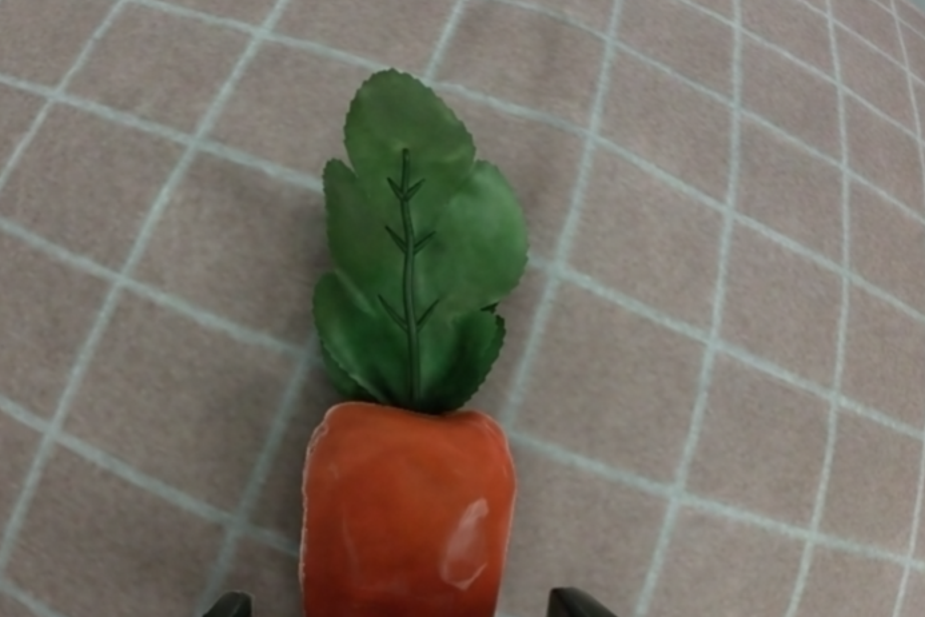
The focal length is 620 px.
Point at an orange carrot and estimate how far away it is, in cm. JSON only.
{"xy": [414, 528], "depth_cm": 8.9}
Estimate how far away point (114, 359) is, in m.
0.130
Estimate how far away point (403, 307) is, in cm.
10.9
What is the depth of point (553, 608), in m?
0.093
